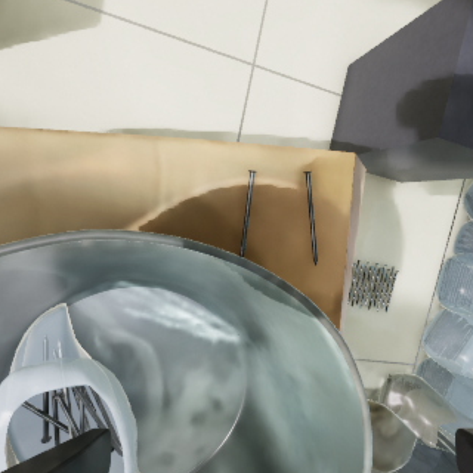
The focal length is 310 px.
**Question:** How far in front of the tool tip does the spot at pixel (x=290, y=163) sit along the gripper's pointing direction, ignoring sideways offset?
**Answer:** Something like 15.3 cm.

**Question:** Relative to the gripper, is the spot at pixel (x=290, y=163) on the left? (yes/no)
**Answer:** No

